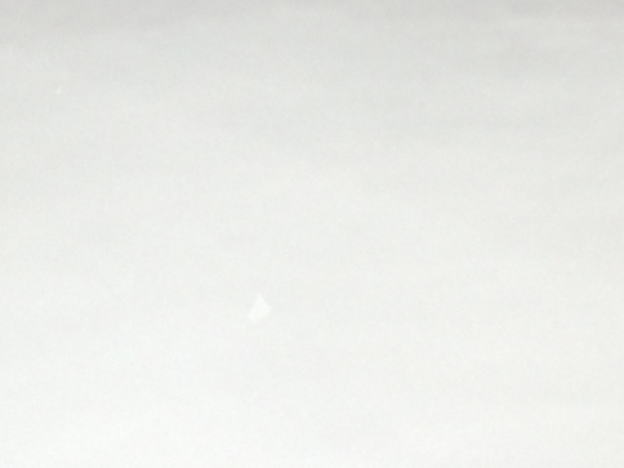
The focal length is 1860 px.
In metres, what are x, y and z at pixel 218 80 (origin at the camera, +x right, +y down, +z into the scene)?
(-0.017, -0.027, 0.329)

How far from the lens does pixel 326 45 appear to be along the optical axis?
0.330 m

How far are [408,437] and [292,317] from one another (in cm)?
2.9

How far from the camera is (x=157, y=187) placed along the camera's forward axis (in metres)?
0.322

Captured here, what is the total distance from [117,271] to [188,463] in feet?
0.122

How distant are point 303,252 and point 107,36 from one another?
0.057m

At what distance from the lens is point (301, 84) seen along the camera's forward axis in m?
0.328

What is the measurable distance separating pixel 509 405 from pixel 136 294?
0.215ft

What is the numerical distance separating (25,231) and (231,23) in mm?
53

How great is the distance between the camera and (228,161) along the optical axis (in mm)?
323

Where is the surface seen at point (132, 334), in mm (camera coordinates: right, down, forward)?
(-30, 17, 310)

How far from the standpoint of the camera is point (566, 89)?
1.061 feet

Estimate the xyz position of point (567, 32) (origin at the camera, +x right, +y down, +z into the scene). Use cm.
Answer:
(4.5, -3.6, 32.9)

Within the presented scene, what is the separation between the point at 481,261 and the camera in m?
0.310

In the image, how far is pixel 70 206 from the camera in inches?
12.66

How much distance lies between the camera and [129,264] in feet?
1.035

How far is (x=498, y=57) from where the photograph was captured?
32.7 centimetres
